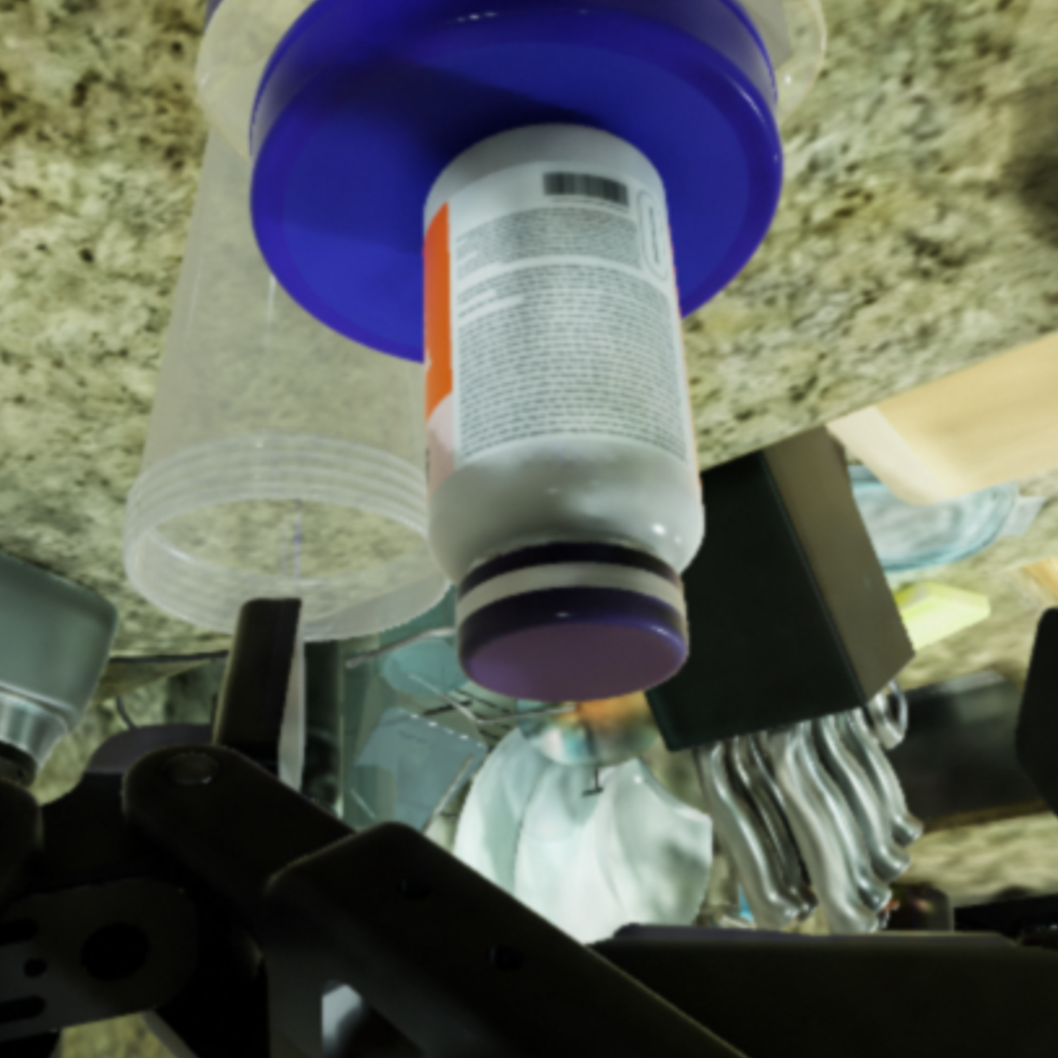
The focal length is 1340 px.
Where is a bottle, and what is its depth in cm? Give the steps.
Position in the image: (526, 323)
Edge pixels: (424, 360), (683, 345)
Size in pixels = √((683 − 424)² + (360 − 345)²) = 259 px
Actual size ≈ 4.8 cm
Depth = focal length × actual size ÷ size in pixels = 1340 × 4.8 ÷ 259 = 24.8 cm
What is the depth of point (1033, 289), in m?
0.575
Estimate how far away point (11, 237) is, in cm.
56.0
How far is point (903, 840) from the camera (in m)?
0.821
